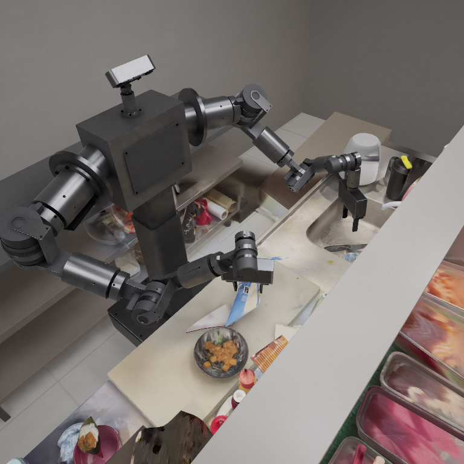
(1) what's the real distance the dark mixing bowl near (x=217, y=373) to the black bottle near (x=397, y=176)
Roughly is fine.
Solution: 1.2 m.
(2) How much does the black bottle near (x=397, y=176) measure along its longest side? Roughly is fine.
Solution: 0.2 m.
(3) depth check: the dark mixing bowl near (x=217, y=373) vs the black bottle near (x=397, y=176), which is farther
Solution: The black bottle.
